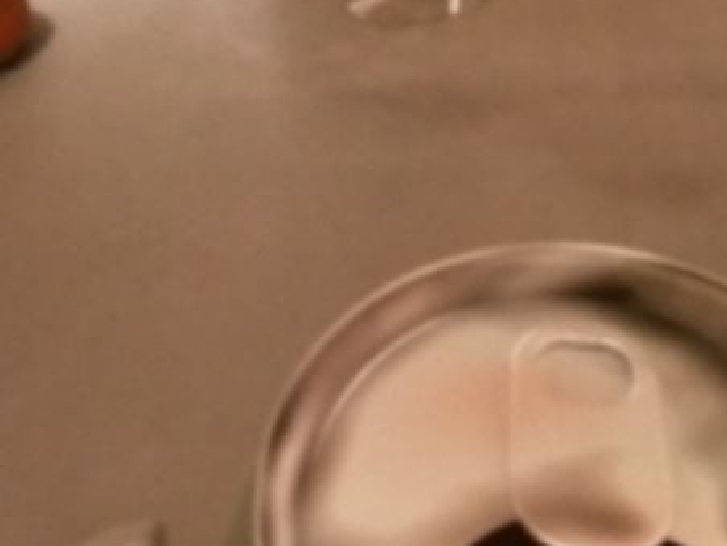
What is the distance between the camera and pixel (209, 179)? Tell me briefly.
Pixel (209, 179) lies at roughly 11.7 inches from the camera.

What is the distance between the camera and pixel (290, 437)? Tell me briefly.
Pixel (290, 437) lies at roughly 2.9 inches from the camera.

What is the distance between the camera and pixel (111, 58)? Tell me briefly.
Pixel (111, 58) lies at roughly 14.3 inches from the camera.

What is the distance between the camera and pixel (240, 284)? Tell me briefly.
Pixel (240, 284) lies at roughly 10.2 inches from the camera.

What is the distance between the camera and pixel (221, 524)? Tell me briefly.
Pixel (221, 524) lies at roughly 8.0 inches from the camera.

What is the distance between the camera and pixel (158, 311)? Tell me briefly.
Pixel (158, 311) lies at roughly 10.0 inches from the camera.

